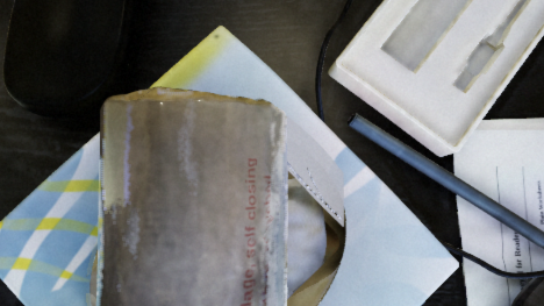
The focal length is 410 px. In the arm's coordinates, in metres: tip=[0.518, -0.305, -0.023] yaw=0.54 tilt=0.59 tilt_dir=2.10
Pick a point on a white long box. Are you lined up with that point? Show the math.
White long box: at (435, 42)
Going straight down, the gripper lands at: (200, 266)
Gap right in the picture ~ 0.152 m
Gap up in the picture ~ 0.131 m
Picture right, in the arm's axes = (cos(yaw), sin(yaw)) = (cos(0.54), sin(0.54)) = (0.858, 0.514)
Picture up, in the arm's axes = (-sin(yaw), cos(yaw)) = (-0.514, 0.858)
Move = gap right * picture right + gap up * picture up = 0.152 * (0.858, 0.514) + 0.131 * (-0.514, 0.858) = (0.063, 0.191) m
Target = tip + move = (0.518, -0.305) + (0.063, 0.191) = (0.581, -0.114) m
Distance to move = sqrt(0.063**2 + 0.191**2) = 0.201 m
Lined up (within 0.02 m)? 0.201 >= 0.02, so no
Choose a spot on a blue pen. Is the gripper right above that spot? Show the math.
Blue pen: at (412, 155)
Going straight down, the gripper lands at: (200, 266)
Gap right in the picture ~ 0.130 m
Gap up in the picture ~ 0.055 m
Picture right, in the arm's axes = (cos(yaw), sin(yaw)) = (cos(0.54), sin(0.54)) = (0.858, 0.514)
Picture up, in the arm's axes = (-sin(yaw), cos(yaw)) = (-0.514, 0.858)
Move = gap right * picture right + gap up * picture up = 0.130 * (0.858, 0.514) + 0.055 * (-0.514, 0.858) = (0.083, 0.114) m
Target = tip + move = (0.518, -0.305) + (0.083, 0.114) = (0.601, -0.191) m
Distance to move = sqrt(0.083**2 + 0.114**2) = 0.141 m
Lined up (within 0.02 m)? 0.141 >= 0.02, so no
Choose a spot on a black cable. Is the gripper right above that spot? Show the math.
Black cable: at (543, 272)
Going straight down, the gripper lands at: (200, 266)
Gap right in the picture ~ 0.202 m
Gap up in the picture ~ -0.016 m
Picture right, in the arm's axes = (cos(yaw), sin(yaw)) = (cos(0.54), sin(0.54)) = (0.858, 0.514)
Picture up, in the arm's axes = (-sin(yaw), cos(yaw)) = (-0.514, 0.858)
Move = gap right * picture right + gap up * picture up = 0.202 * (0.858, 0.514) + (-0.016) * (-0.514, 0.858) = (0.182, 0.090) m
Target = tip + move = (0.518, -0.305) + (0.182, 0.090) = (0.700, -0.215) m
Distance to move = sqrt(0.182**2 + 0.090**2) = 0.203 m
Lined up (within 0.02 m)? 0.203 >= 0.02, so no
